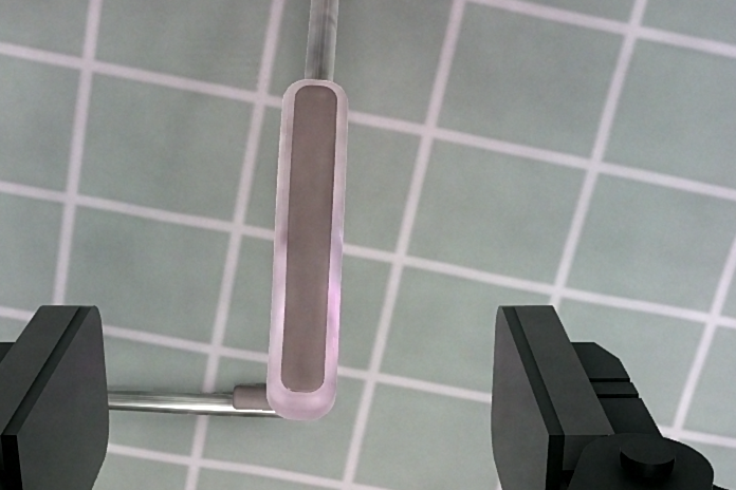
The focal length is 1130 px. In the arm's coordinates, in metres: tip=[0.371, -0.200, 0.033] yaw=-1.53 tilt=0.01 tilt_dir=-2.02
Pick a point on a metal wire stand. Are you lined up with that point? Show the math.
Metal wire stand: at (305, 337)
Spot straight below the gripper: (308, 204)
Error right in the image ≈ 0.000 m
Error up in the image ≈ -0.019 m
Image right, in the arm's axes = (cos(yaw), sin(yaw)) = (cos(-1.53), sin(-1.53)) = (0.041, -0.999)
Image up, in the arm's axes = (-sin(yaw), cos(yaw)) = (0.999, 0.041)
Move = error right × image right + error up × image up = 0.000 × (0.041, -0.999) + (-0.019) × (0.999, 0.041) = (-0.019, -0.001) m
Goal = tip + move = (0.371, -0.200) + (-0.019, -0.001) = (0.352, -0.201) m
Length of the move = √((-0.019)² + (-0.001)²) = 0.019 m
Lined up (within 0.02 m)? 0.019 < 0.02, so yes
